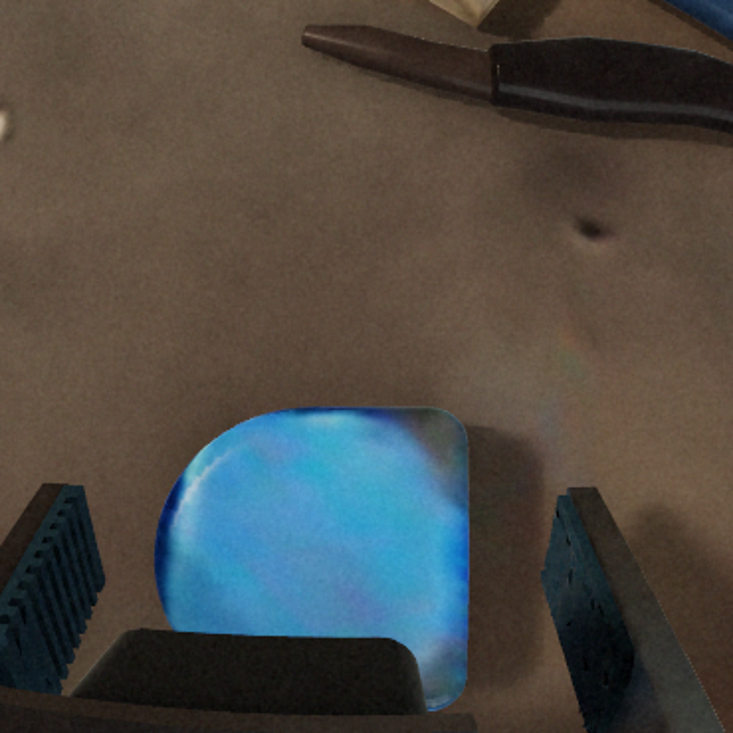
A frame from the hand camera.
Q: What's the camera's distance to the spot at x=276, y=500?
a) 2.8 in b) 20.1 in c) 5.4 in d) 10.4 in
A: c) 5.4 in
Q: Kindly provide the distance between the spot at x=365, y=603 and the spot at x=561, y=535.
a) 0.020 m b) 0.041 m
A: b) 0.041 m
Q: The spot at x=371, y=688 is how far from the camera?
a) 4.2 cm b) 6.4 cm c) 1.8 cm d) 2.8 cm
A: a) 4.2 cm
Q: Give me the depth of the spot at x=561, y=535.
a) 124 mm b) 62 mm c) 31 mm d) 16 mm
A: a) 124 mm
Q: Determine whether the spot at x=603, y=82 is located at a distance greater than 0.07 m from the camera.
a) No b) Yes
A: b) Yes
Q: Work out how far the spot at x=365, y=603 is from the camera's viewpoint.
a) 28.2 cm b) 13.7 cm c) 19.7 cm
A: b) 13.7 cm
